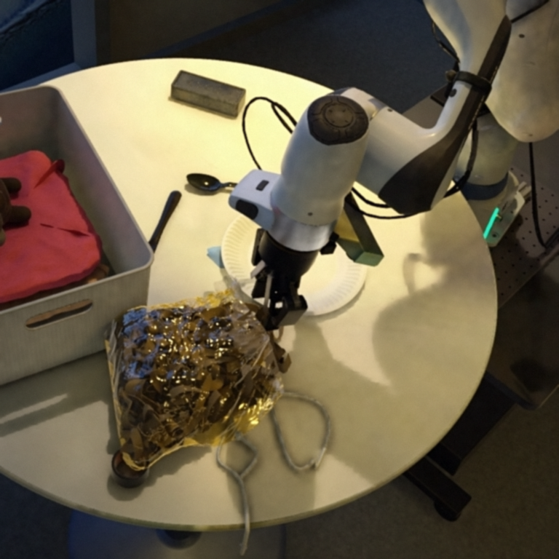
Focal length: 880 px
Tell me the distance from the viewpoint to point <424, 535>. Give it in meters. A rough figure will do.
2.3 m
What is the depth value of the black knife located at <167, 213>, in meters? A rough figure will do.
1.4 m
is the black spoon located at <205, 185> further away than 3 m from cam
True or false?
False
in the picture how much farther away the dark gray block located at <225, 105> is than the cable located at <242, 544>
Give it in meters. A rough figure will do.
0.4 m
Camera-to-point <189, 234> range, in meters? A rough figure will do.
1.4 m
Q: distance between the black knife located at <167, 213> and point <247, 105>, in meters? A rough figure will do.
0.3 m
